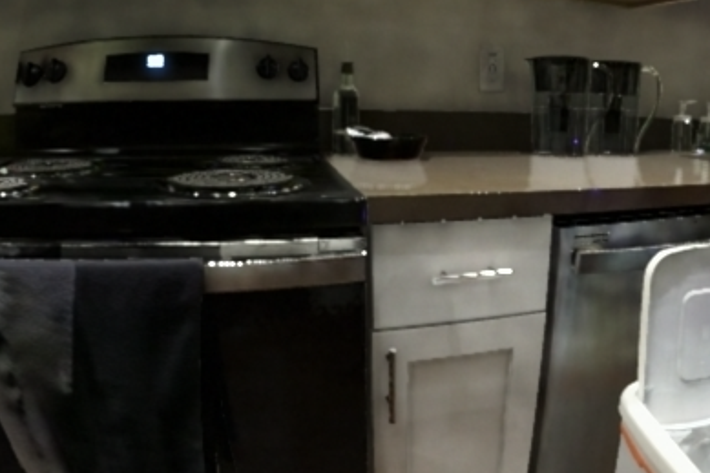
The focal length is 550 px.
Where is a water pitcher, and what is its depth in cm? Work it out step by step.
Pixel: (550, 72)
Edges: (568, 54), (568, 156)
Size in pixels = 156 - 54 = 102 px
Real size: about 25.7 cm
Depth = focal length * real size / size in pixels = 550 * 25.7 / 102 = 138.6 cm
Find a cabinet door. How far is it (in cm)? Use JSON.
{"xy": [471, 419], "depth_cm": 87.4}
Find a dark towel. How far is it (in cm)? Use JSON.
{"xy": [130, 377], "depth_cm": 58.8}
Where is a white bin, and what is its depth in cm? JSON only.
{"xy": [698, 360], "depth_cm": 82.7}
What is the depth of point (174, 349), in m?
0.611
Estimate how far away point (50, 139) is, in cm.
108.2
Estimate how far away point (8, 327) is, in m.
0.532
